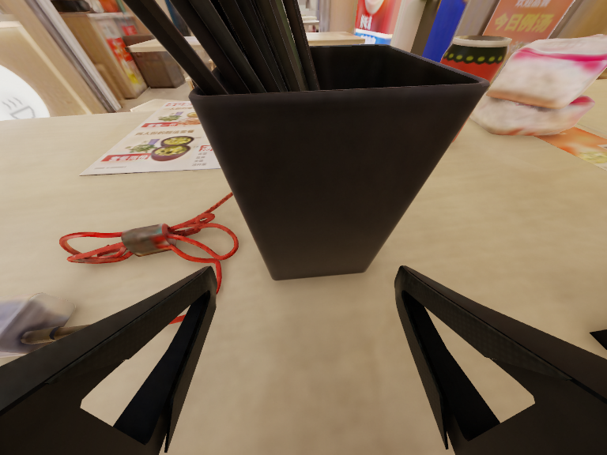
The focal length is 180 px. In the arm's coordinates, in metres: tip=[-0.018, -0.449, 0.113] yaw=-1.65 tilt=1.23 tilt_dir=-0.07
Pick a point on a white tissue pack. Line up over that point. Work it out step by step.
White tissue pack: at (544, 82)
Spot straight below the gripper: (305, 307)
Offset right in the picture ≈ 0.337 m
Offset up in the picture ≈ 0.275 m
Picture right, in the arm's axes = (cos(yaw), sin(yaw)) = (cos(-1.65), sin(-1.65)) = (-0.079, -0.997)
Picture up, in the arm's axes = (-sin(yaw), cos(yaw)) = (0.997, -0.079)
Move = offset right × picture right + offset up × picture up = 0.337 × (-0.079, -0.997) + 0.275 × (0.997, -0.079) = (0.248, -0.358) m
Target = tip + move = (-0.018, -0.449) + (0.248, -0.358) = (0.230, -0.807) m
Length of the move = √(0.248² + (-0.358)²) = 0.436 m
Lined up to begin with (within 0.02 m)? 0.436 ≥ 0.02, so no
